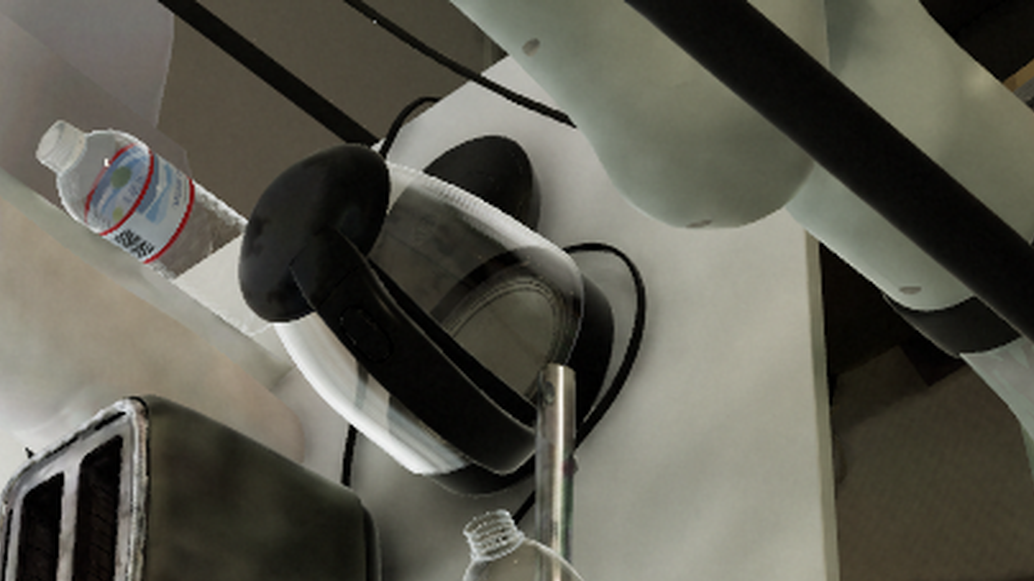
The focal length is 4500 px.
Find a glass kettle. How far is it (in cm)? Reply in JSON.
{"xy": [395, 272], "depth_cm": 254.0}
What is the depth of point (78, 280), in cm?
269.8
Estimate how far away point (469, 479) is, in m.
2.63
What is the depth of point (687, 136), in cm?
195.6
